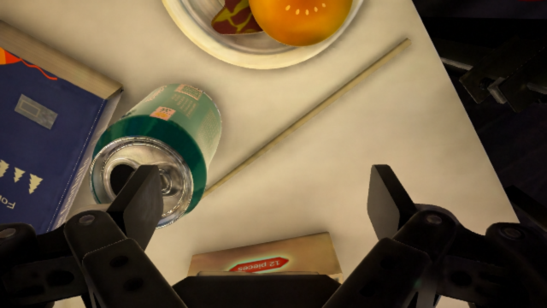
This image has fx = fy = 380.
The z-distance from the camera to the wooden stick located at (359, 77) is 300 millimetres.
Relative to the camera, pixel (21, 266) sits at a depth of 99 millimetres.
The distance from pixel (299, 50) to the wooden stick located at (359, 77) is 54 millimetres.
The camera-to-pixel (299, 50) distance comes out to 281 millimetres.
